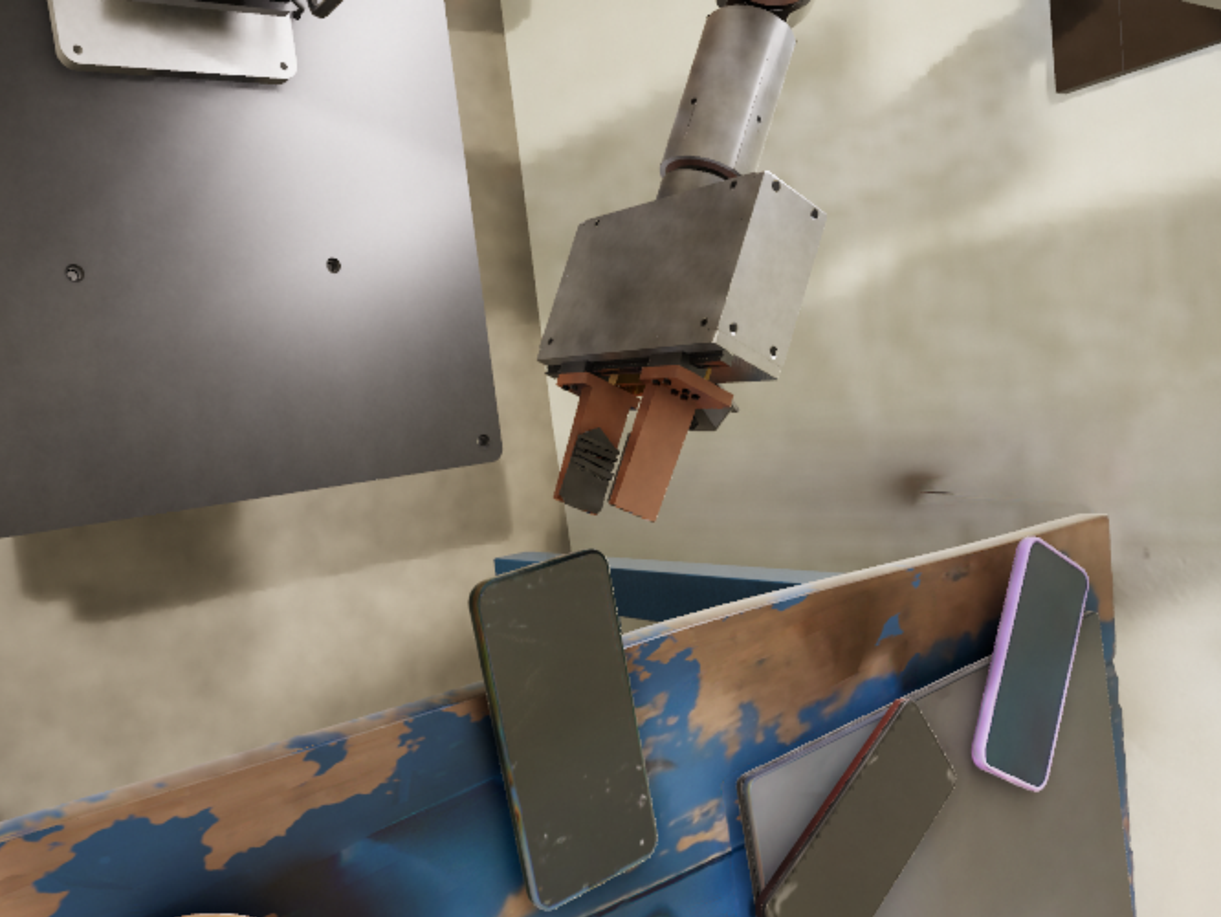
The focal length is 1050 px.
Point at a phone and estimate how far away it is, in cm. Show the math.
Pixel: (547, 743)
Edge pixels: (534, 563), (598, 885)
Size in pixels = √((598 − 534)² + (885 − 563)²) = 328 px
Real size ≈ 16.5 cm
Depth = focal length × real size ÷ size in pixels = 1050 × 16.5 ÷ 328 = 52.8 cm
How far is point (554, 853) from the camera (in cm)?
50.6
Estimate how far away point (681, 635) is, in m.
0.563
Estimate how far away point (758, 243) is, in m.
0.466
